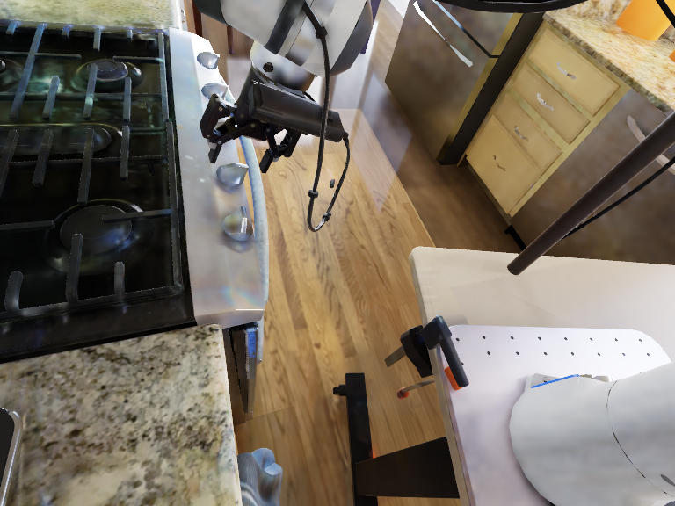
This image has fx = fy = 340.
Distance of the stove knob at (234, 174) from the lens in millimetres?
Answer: 577
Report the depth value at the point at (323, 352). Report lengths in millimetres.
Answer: 1373
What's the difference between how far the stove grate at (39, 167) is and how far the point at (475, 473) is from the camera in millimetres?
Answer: 77
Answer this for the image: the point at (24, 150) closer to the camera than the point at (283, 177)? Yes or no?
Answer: Yes.
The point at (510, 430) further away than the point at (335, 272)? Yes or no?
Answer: No.
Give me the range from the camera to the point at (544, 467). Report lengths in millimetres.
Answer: 407
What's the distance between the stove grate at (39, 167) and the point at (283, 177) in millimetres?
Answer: 1431
